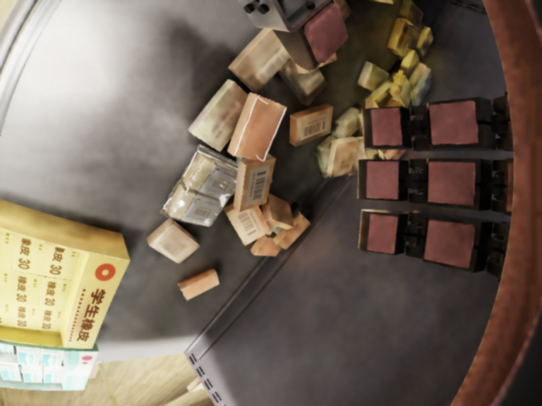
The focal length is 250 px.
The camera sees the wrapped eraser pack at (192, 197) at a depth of 17 centimetres.
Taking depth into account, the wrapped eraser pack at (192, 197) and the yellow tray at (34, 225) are 11 centimetres apart.
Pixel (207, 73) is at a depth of 13 centimetres.
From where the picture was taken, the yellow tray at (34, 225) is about 10 centimetres away.
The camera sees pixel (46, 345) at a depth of 13 centimetres.
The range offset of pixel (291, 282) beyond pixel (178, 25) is 18 centimetres.
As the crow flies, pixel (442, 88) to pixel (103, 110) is 32 centimetres.
